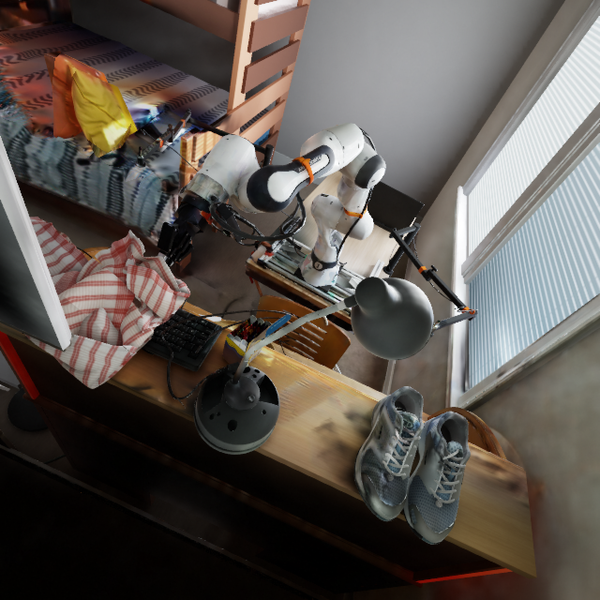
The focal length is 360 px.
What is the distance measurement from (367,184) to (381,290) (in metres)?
0.696

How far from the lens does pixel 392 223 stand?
6.766 feet

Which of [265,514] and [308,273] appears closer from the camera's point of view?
[265,514]

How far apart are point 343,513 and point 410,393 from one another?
0.364m

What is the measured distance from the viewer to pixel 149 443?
3.392 ft

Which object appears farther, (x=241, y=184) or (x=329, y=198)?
(x=329, y=198)

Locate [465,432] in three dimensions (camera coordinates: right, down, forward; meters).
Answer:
(0.349, 0.280, 0.770)

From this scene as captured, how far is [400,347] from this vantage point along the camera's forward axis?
515 mm

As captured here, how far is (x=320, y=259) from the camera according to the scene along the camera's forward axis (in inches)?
59.76

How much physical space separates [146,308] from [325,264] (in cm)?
90.5

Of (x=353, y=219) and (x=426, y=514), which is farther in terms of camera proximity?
(x=353, y=219)

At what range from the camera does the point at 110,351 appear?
0.680 m

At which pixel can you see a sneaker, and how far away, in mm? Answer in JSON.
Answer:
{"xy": [429, 481], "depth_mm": 698}

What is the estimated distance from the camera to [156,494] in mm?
1389

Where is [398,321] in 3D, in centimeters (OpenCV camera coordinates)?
(13.4, 2.9, 49.5)

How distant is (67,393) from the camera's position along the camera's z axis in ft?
3.188

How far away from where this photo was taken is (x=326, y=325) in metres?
1.474

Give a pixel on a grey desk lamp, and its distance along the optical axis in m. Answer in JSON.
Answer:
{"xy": [387, 332], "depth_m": 0.502}

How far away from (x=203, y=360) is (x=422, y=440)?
19.97 inches
